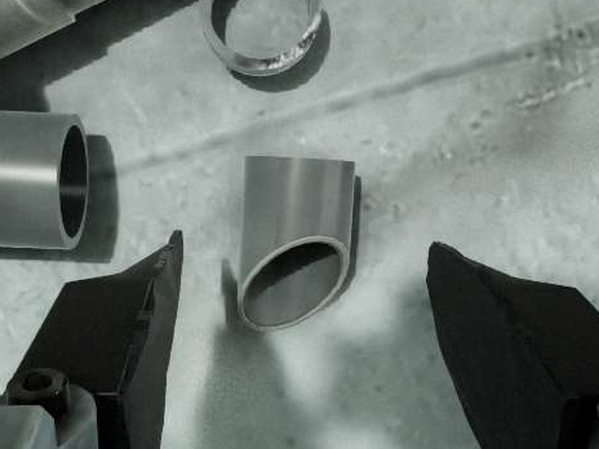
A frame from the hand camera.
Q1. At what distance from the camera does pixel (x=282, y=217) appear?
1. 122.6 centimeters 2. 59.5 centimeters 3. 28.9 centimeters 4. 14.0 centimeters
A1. 4

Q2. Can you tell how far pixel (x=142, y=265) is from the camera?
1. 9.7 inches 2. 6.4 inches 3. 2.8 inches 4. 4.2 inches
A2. 4

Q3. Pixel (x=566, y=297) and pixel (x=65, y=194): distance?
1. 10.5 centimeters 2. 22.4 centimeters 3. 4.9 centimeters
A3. 1

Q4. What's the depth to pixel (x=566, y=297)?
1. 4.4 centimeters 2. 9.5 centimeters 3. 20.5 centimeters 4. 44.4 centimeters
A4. 2

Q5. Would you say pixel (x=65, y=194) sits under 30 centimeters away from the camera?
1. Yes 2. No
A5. 1

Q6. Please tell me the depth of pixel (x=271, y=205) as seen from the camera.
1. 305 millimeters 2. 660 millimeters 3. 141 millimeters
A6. 3

